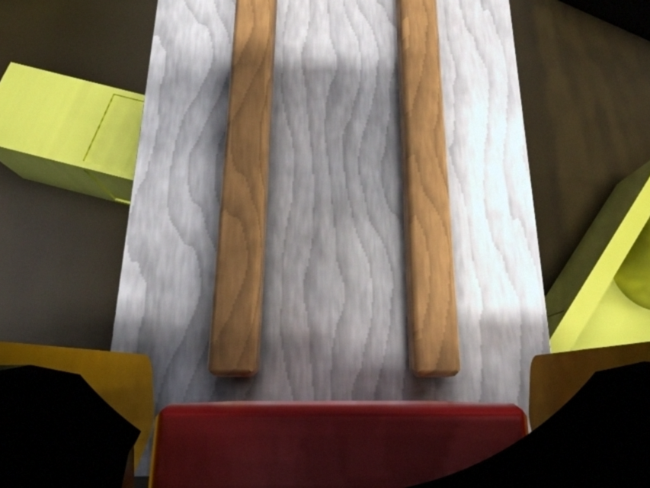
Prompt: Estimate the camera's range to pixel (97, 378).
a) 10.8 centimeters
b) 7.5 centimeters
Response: b) 7.5 centimeters

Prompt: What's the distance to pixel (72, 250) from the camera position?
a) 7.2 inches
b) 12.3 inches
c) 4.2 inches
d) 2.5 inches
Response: a) 7.2 inches

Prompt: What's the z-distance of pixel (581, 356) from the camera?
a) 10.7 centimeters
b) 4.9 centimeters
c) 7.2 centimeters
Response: c) 7.2 centimeters

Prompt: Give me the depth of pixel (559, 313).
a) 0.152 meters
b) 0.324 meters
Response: a) 0.152 meters

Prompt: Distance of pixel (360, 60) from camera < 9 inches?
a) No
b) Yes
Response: b) Yes

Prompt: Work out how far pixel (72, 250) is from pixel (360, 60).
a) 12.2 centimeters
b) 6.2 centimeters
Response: a) 12.2 centimeters

